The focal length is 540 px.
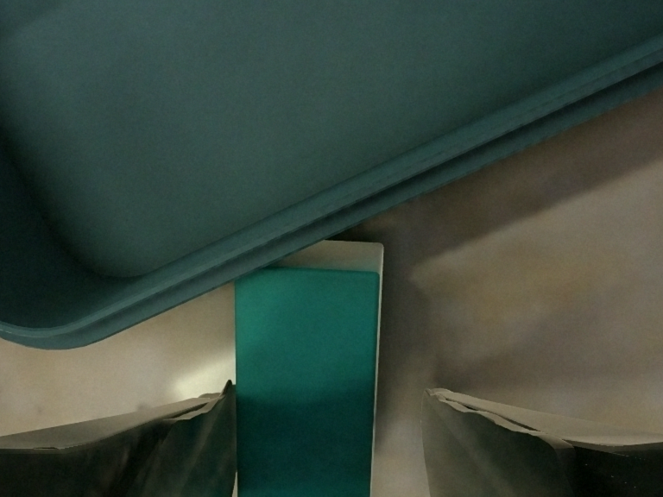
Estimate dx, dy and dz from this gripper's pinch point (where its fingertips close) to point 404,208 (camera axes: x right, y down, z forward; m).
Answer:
(0.015, -0.033, 0.009)

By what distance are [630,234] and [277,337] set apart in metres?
0.07

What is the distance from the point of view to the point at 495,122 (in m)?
0.08

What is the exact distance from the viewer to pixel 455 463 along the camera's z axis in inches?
3.24

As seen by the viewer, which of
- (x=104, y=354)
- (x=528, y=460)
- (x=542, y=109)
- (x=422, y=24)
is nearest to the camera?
(x=528, y=460)

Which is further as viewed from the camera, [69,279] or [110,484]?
[69,279]

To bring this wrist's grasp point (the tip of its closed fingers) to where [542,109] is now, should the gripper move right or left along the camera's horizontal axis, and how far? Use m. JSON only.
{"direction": "right", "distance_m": 0.030}

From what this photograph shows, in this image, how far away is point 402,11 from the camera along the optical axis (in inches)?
4.13

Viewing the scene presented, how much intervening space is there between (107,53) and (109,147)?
0.02 metres

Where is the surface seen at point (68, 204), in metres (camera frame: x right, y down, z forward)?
(-0.058, -0.010, 0.121)

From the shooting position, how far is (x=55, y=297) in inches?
4.26

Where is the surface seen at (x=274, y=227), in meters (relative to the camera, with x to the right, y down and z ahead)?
(-0.009, -0.003, 0.087)

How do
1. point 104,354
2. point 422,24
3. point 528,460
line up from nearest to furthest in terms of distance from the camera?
point 528,460
point 422,24
point 104,354

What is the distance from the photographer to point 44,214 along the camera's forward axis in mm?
122

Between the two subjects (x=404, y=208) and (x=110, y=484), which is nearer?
(x=110, y=484)

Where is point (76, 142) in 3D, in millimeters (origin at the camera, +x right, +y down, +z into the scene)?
(-55, -23, 118)

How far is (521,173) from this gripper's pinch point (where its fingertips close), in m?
0.06

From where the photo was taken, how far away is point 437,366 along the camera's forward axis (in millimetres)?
120

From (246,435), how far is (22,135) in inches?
3.17

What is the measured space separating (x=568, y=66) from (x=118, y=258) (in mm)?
102

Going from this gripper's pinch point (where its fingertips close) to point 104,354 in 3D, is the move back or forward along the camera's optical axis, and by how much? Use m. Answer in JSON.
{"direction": "forward", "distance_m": 0.024}

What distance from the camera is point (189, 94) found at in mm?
113

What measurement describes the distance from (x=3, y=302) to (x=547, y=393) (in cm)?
11.1

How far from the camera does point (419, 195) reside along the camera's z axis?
0.08m

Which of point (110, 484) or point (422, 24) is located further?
point (422, 24)

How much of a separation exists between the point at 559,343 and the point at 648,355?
18mm

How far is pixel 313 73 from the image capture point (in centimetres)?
10.9
